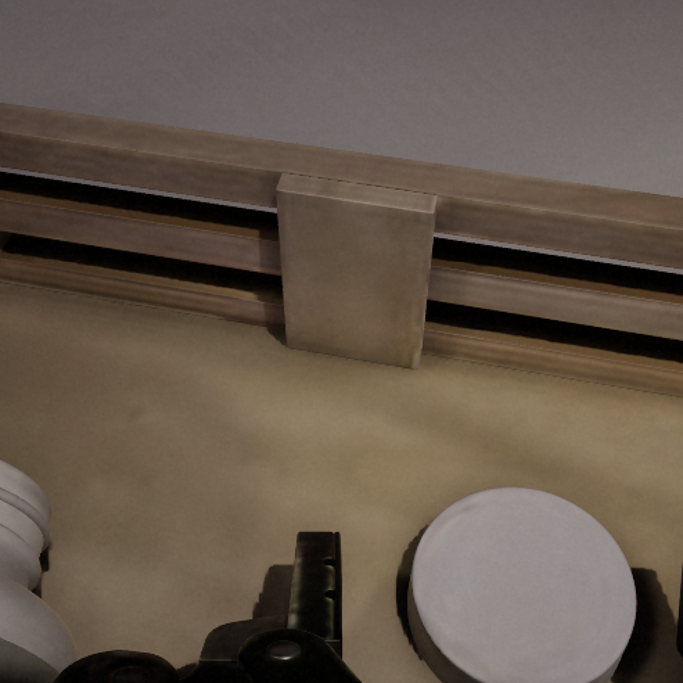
Camera distance of point [136, 223]?
Approx. 20.2 cm.
Along the viewing direction, how far away is the white lid located at [534, 603]?
Approx. 16.8 cm.
Please report the distance between the lens and point [233, 498].
Approx. 19.3 cm.
From the camera, how far is point [615, 522]?
Approx. 19.0 cm.
Answer this for the image: point [363, 261] closer to the camera than point [624, 646]? Reply YES or NO.
NO.
Compute the norm of the vector from point [615, 522] to the white lid located at [534, 603].
Approx. 3.2 cm.
Which is more close to camera, point [333, 582] or point [266, 9]?
Point [333, 582].
